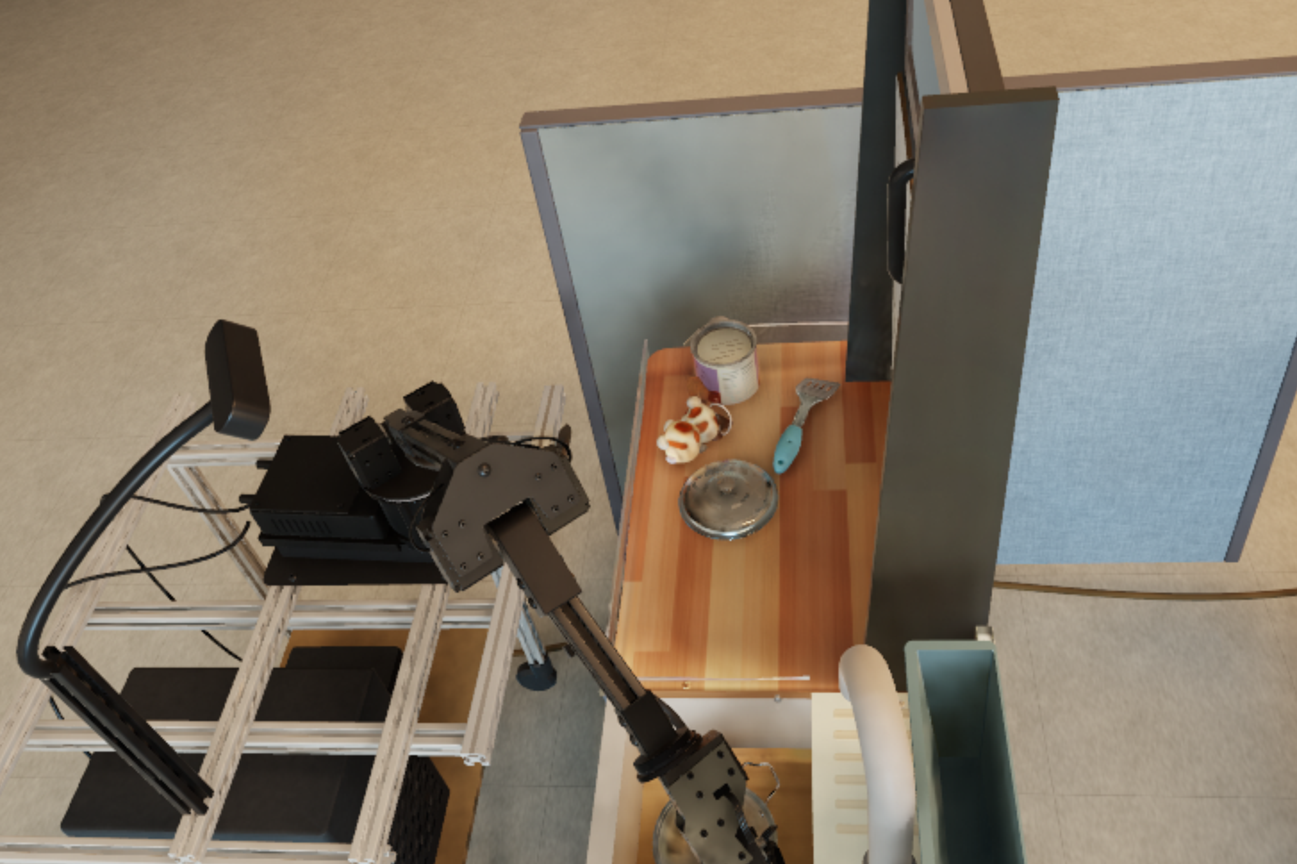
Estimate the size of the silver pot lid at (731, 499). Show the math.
Physical span ~ 9.0 cm
Edge pixels: (677, 499), (777, 499)
Apparent span = 777 - 677 = 100 px
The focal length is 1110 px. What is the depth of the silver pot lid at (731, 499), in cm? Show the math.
Distance = focal length * physical span / apparent span = 1110 * 9.0 / 100 = 99.9 cm
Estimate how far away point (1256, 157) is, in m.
1.082
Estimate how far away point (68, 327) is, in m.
2.170
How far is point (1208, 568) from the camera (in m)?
1.480
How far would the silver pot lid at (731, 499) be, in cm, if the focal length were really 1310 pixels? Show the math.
Distance = focal length * physical span / apparent span = 1310 * 9.0 / 100 = 117.9 cm
